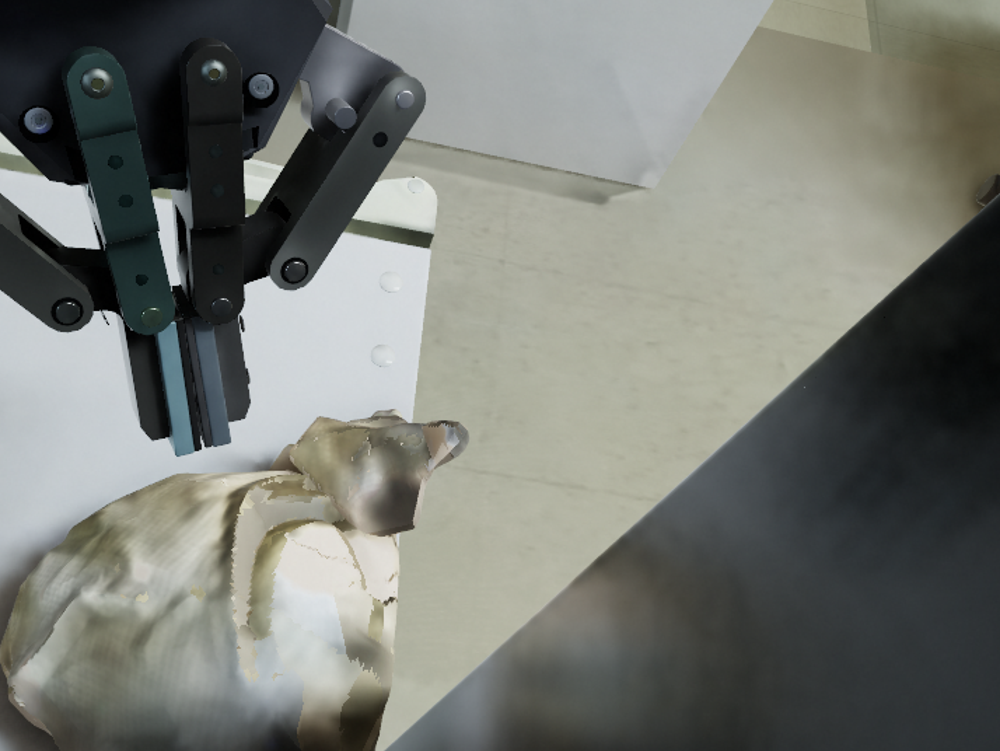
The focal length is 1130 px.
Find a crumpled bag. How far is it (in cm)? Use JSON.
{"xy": [258, 634], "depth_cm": 35.3}
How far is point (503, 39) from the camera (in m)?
1.394
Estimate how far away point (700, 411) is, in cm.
149.1
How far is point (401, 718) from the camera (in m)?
1.231
